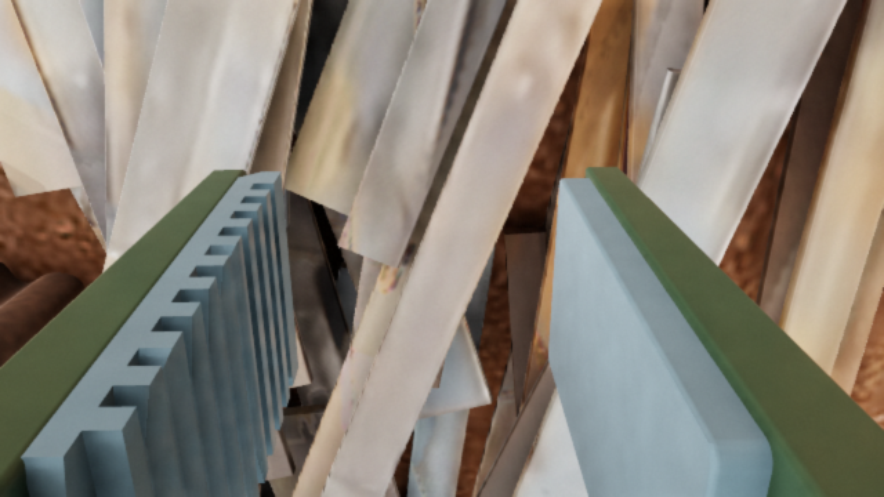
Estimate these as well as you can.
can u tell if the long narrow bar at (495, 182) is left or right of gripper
Right
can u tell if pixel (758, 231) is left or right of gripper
Right
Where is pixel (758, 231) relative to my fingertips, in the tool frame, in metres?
0.116 m right, then 0.059 m down, then 0.160 m forward
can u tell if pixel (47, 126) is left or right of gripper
Left
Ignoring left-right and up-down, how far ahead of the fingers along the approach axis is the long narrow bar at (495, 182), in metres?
Around 0.122 m
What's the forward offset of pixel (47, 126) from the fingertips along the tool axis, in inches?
Around 5.8 in
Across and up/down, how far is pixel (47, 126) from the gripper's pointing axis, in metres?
0.113 m left, then 0.018 m down
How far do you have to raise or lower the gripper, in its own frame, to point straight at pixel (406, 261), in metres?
0.056 m down
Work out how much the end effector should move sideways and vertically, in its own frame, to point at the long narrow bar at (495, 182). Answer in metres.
0.020 m right, then 0.029 m down
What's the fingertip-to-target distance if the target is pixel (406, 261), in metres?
Around 0.140 m
